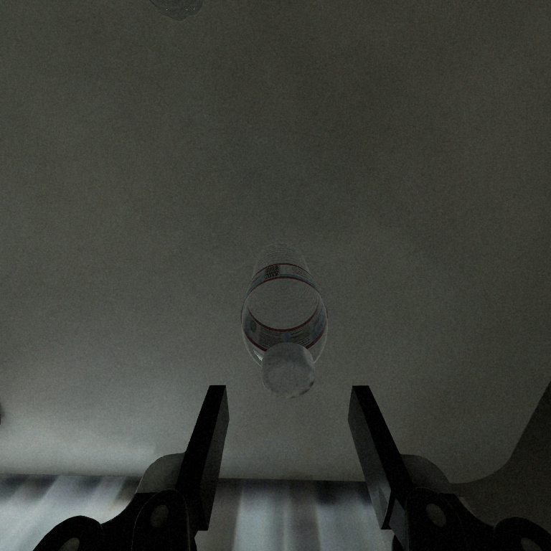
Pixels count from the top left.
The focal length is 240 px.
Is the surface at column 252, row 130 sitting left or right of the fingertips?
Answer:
Left.
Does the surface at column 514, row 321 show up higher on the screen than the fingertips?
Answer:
Yes.
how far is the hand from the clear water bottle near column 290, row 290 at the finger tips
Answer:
6.2 centimeters.
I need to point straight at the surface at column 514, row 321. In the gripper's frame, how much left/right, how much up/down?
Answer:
Right: 32.9 centimeters, then down: 8.9 centimeters.
